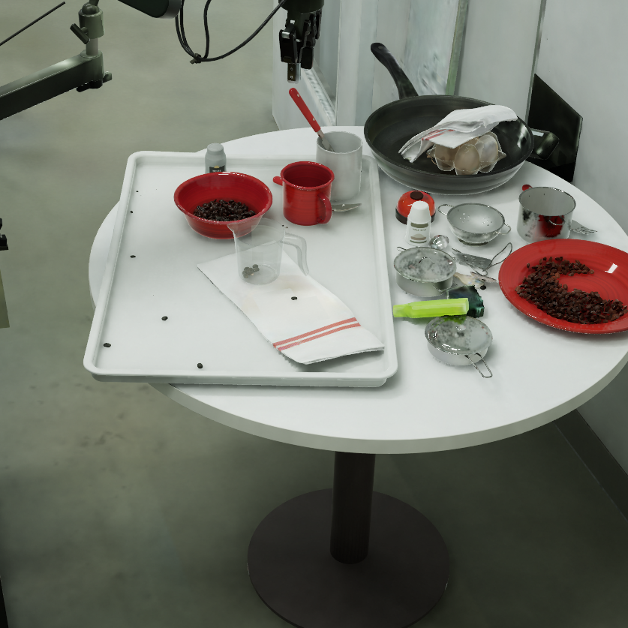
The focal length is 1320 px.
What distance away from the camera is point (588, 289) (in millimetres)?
2117

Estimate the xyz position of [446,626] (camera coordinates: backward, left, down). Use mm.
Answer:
(-2483, -250, 590)

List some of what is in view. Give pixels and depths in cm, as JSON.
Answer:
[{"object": "white shaker", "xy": [417, 220], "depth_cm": 218.7}, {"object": "white towel", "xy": [480, 118], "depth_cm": 232.1}, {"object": "green bottle", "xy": [425, 308], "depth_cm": 201.1}, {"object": "white napkin", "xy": [289, 326], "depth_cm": 200.3}]

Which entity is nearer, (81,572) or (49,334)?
(81,572)

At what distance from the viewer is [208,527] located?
8.776 feet

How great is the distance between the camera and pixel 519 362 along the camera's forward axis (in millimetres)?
1964

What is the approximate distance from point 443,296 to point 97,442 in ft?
3.53

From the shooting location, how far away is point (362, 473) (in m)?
2.42

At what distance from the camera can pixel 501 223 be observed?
2.22 m

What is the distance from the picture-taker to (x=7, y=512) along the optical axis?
8.837ft

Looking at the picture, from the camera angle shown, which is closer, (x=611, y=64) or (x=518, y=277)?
(x=518, y=277)

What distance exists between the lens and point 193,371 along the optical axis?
6.155 ft

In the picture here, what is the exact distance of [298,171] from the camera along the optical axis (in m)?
2.26

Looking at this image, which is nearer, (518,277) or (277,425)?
(277,425)

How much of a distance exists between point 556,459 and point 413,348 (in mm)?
999

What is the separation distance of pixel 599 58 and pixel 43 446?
4.619 ft

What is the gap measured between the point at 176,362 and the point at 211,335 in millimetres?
82

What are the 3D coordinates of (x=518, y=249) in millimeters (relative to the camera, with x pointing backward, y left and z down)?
(-2167, -335, -106)
